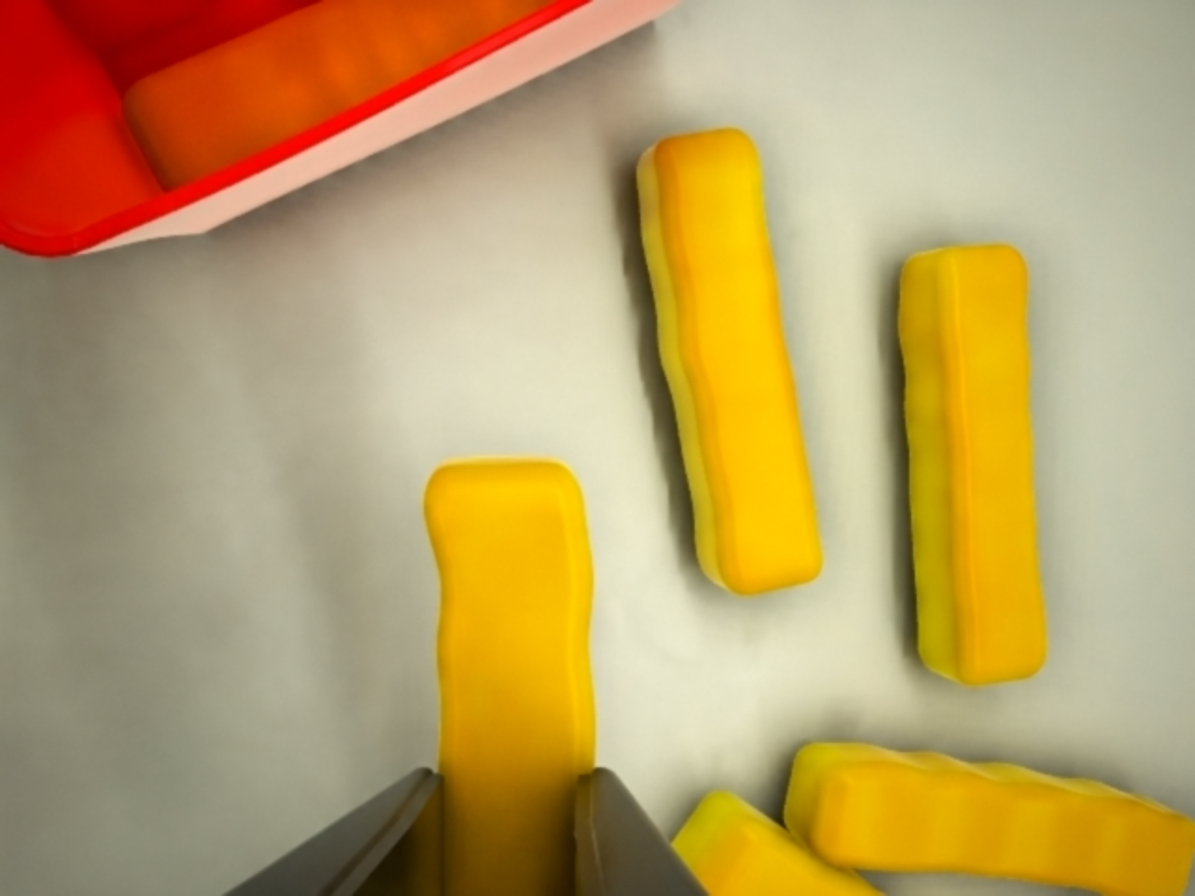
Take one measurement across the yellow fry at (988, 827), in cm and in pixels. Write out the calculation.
True span ≈ 1.5 cm
Edges: (983, 875), (997, 763)
Span in pixels = √((997 - 983)² + (875 - 763)²) = 113 px
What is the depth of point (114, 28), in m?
0.126
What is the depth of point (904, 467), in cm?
15.7
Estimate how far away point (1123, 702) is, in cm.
16.5
